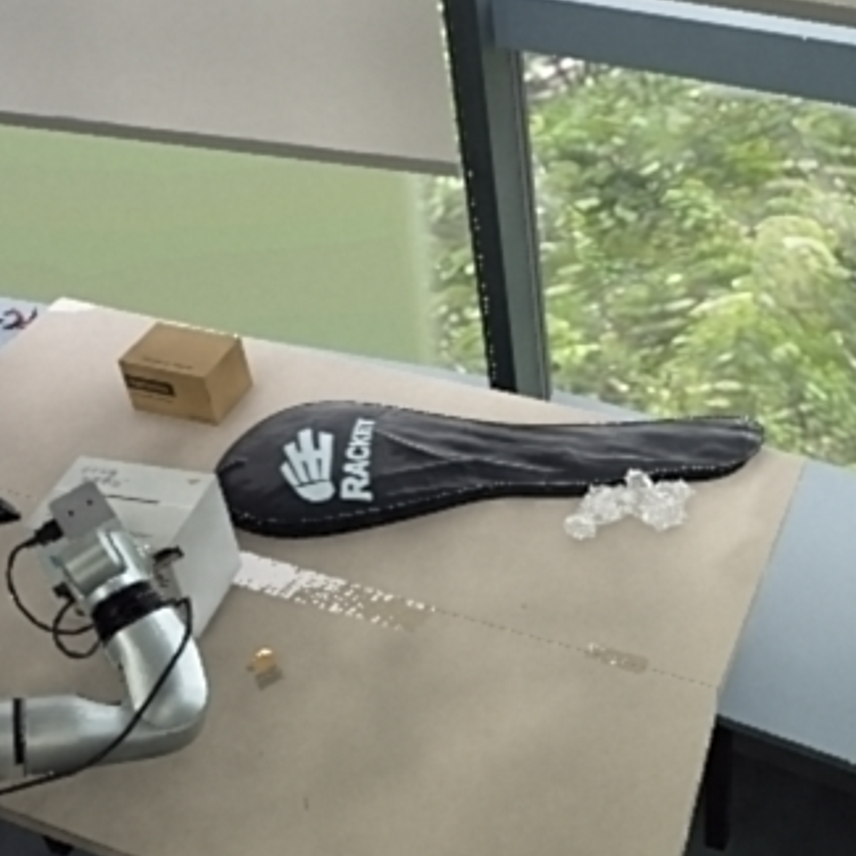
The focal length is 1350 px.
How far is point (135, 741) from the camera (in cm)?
112.1
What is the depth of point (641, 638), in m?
1.488
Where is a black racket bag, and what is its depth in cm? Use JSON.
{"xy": [338, 456], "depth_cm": 168.9}
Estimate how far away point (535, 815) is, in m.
1.320
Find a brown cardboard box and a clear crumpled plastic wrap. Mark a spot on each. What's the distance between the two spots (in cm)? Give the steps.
Brown cardboard box: pixel (148, 370), depth ≈ 177.8 cm
Clear crumpled plastic wrap: pixel (654, 509), depth ≈ 161.8 cm
Offset in the image plane ≈ 68.1 cm
Depth offset = 177.8 − 161.8 = 16.0 cm
Straight-line distance = √(offset in the image plane² + depth offset²) = √(68.1² + 16.0²) = 70.0 cm
